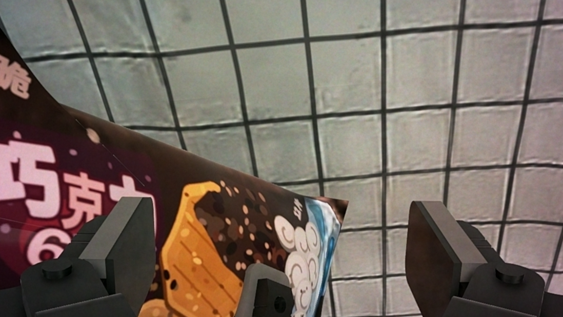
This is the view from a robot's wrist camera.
Can you tell how far the surface at <548, 24> is from the camera in inches? Reply in plain English.
The distance from the camera to the surface at <548, 24> comes out to 11.8 inches.

Estimate, in the real 3D scene, the distance from the surface at <481, 296> to the surface at <276, 186>. Answer in inches. Reply in plain English.
Measured in 3D, the distance from the surface at <481, 296> to the surface at <276, 186> is 7.3 inches.

what depth is the surface at <154, 106> at
Answer in inches. Reply in plain English.
In camera coordinates, the surface at <154, 106> has a depth of 13.3 inches.

Between the surface at <1, 106> and the surface at <470, 70>, how far is it in inches? Reply in plain English.
The estimated distance from the surface at <1, 106> to the surface at <470, 70> is 8.8 inches.

